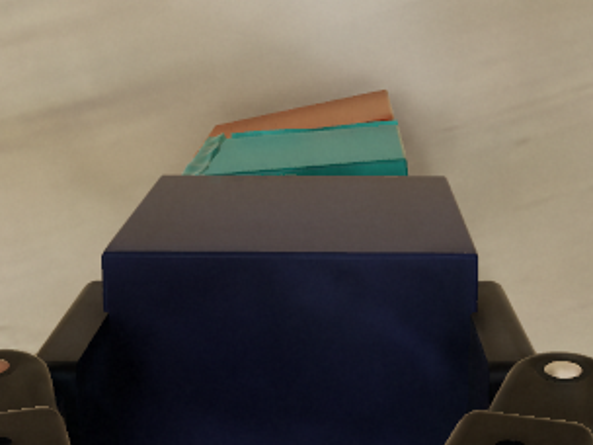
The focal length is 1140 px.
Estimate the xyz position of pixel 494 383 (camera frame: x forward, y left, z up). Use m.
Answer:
(0.131, -0.023, -0.019)

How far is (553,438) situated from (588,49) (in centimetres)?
23.4

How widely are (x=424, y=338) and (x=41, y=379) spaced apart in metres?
0.053

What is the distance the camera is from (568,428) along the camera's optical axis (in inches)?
3.84

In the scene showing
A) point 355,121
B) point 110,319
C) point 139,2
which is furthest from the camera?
point 139,2

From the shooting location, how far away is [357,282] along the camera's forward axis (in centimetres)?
14.9

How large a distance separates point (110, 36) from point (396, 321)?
0.191m

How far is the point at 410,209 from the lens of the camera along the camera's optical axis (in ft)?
0.562

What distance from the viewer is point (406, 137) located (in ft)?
1.054

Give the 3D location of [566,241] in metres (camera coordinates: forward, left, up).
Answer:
(0.326, -0.078, -0.005)

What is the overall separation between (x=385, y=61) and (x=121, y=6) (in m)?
0.074

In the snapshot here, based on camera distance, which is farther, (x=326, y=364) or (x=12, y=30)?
(x=12, y=30)

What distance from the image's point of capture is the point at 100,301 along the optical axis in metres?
0.156

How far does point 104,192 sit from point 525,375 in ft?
0.734

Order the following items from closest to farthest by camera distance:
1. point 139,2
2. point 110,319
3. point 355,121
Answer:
point 110,319 → point 355,121 → point 139,2

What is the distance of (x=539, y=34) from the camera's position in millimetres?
313

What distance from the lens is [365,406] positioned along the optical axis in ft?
0.503

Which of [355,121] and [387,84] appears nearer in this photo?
[355,121]

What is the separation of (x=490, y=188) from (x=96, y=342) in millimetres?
198

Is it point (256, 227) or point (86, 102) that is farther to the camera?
point (86, 102)

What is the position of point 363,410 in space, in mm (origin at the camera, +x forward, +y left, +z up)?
(153, -9, -25)

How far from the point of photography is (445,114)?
31.9 centimetres

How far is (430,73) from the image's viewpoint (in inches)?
12.46
